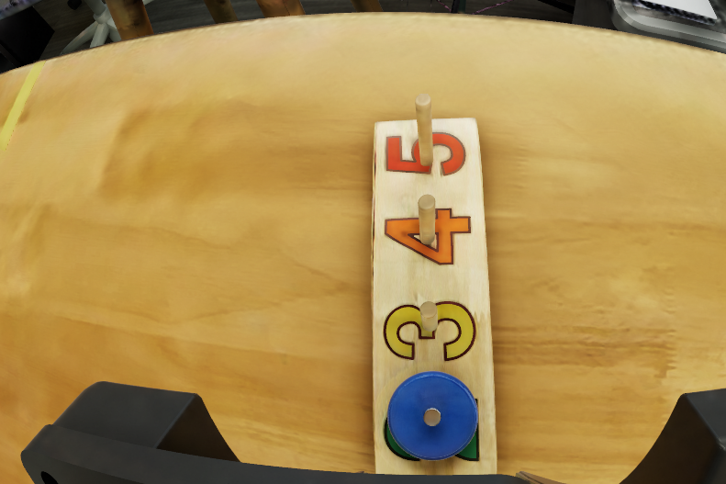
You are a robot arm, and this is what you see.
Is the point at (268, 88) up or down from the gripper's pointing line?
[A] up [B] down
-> A
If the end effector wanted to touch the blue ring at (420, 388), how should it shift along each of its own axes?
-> Left 0.009 m, up 0.007 m, forward 0.045 m.
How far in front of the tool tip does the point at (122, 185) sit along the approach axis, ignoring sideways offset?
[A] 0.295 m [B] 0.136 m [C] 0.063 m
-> B
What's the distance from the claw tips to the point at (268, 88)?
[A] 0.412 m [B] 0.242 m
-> B
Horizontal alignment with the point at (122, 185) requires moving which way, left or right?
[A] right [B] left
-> B
